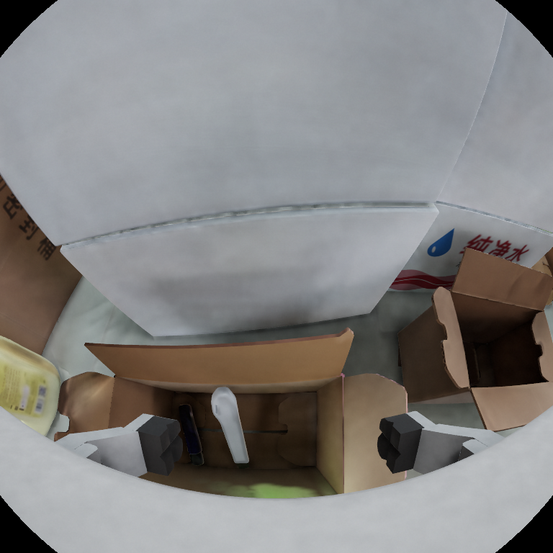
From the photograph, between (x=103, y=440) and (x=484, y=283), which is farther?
(x=484, y=283)

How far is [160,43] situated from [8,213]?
0.392 metres

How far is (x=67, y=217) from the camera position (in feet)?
0.443

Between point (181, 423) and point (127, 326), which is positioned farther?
point (127, 326)

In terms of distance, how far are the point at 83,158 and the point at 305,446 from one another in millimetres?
362

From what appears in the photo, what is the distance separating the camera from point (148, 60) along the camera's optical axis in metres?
0.070

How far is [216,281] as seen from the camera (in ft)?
0.745

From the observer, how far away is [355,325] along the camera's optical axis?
0.349 m

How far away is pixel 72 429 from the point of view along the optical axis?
0.377 ft

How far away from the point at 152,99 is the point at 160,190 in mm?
62

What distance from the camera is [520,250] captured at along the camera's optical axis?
243 millimetres

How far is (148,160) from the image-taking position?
4.67 inches

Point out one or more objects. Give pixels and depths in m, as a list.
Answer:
- small purple cutter (192,440): 0.249 m

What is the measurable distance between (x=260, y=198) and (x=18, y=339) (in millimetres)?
493

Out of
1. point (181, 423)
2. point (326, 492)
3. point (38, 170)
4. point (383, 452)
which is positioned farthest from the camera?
point (181, 423)

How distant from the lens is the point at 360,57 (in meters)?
0.081

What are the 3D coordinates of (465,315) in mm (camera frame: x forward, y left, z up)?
(250, -249, -52)

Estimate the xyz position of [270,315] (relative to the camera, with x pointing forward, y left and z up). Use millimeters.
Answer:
(308, 8, -49)
